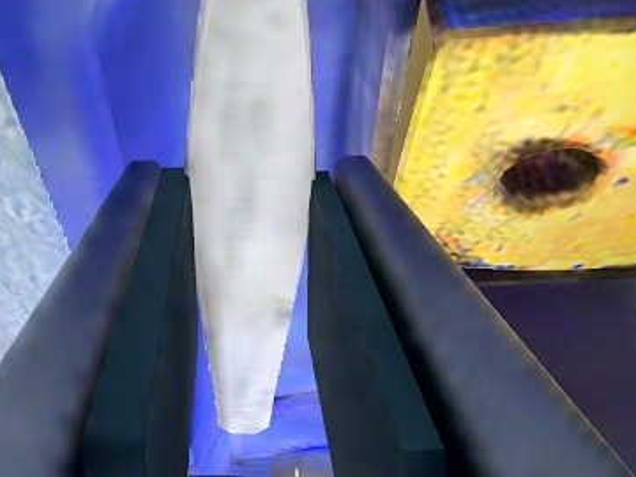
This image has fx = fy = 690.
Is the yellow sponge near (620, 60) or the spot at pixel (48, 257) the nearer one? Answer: yellow sponge near (620, 60)
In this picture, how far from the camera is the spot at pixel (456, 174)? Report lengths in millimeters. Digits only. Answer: 122
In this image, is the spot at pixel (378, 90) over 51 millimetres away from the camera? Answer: yes
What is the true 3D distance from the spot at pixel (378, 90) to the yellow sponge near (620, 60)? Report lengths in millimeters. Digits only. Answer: 34
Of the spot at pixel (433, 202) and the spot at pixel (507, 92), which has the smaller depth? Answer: spot at pixel (507, 92)
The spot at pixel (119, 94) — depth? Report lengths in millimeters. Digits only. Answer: 101
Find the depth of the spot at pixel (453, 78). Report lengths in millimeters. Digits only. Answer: 102
